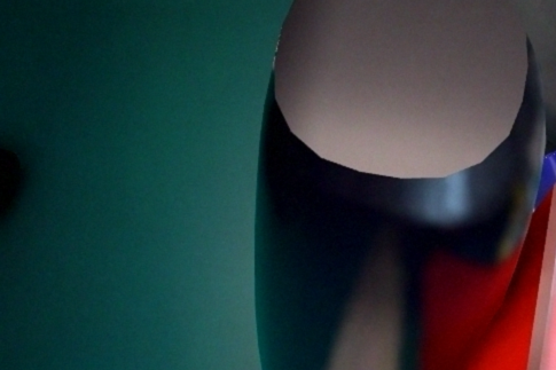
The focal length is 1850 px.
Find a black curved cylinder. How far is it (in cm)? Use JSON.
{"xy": [416, 229], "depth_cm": 36.6}
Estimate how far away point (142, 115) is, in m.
0.587
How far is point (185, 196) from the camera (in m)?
0.577
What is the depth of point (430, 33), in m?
0.371
